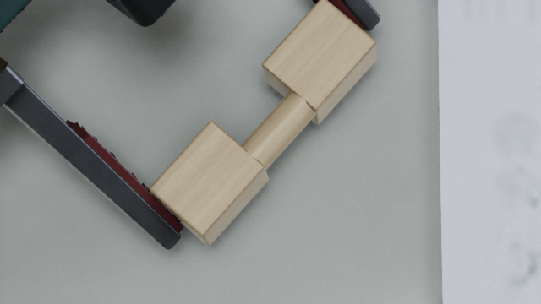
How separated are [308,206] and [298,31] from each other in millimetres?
55

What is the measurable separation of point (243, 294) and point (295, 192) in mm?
32

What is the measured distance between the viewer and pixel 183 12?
20.26 inches

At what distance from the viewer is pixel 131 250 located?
502mm

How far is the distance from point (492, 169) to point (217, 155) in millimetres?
82

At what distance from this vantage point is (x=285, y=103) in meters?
0.473

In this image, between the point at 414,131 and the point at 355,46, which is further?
the point at 414,131

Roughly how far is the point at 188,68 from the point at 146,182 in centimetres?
3.5

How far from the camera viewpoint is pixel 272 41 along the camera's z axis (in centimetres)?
51.2

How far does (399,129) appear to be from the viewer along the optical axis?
50.6 cm

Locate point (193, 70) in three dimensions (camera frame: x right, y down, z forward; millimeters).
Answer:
(-22, -23, 511)

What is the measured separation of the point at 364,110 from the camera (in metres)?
0.507

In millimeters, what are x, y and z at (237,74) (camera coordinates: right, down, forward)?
(-10, -22, 511)

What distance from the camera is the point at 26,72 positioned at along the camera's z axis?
51.3cm

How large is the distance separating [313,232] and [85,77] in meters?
0.079

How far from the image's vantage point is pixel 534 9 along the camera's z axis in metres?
0.509

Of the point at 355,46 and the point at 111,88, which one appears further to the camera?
the point at 111,88

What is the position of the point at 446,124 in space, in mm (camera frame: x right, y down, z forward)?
(50, -8, 503)

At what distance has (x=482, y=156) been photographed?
50.1 cm

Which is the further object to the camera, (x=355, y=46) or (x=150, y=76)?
(x=150, y=76)
